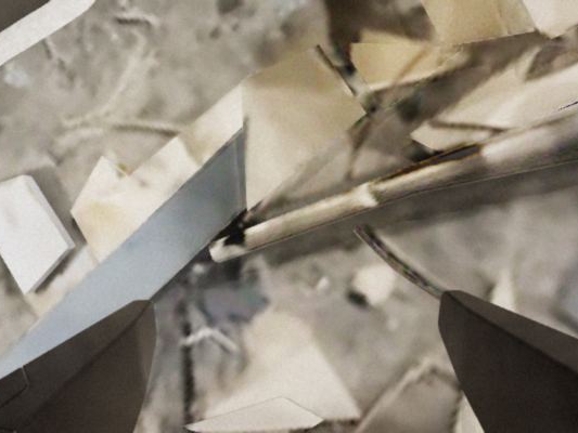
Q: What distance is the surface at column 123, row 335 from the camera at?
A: 8.6cm
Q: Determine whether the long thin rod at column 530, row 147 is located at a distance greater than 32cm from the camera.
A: no
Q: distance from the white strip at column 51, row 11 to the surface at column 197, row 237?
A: 10.5cm
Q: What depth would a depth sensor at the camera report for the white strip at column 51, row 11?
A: 17.8cm
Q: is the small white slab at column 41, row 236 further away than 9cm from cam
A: yes
